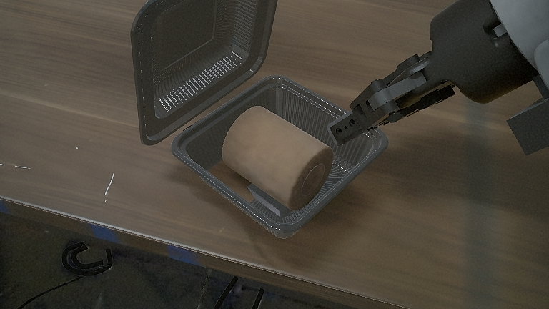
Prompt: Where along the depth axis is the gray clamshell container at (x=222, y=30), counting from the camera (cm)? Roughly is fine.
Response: 44

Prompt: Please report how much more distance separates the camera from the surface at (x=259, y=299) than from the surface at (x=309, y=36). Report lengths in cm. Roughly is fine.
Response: 69

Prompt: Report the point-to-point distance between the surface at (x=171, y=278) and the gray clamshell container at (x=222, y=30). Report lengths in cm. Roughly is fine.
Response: 100

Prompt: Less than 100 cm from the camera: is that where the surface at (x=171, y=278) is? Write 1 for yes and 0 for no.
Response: 0

